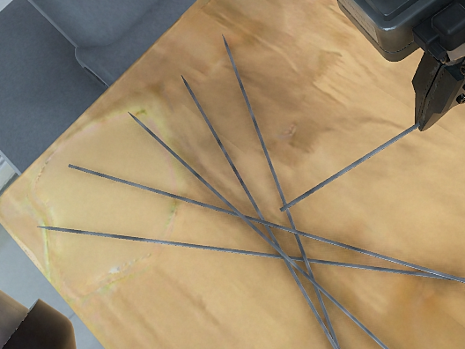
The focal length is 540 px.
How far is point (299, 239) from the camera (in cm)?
38.5
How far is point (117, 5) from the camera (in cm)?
74.0
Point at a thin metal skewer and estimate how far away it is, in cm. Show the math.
Location: (304, 195)
Edges: (280, 210), (419, 124)
Size in pixels = √((419 - 280)² + (210 - 124)²) = 163 px
Actual size ≈ 9.7 cm
Depth = focal length · actual size / size in pixels = 540 · 9.7 / 163 = 32.1 cm
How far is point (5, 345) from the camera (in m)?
0.131
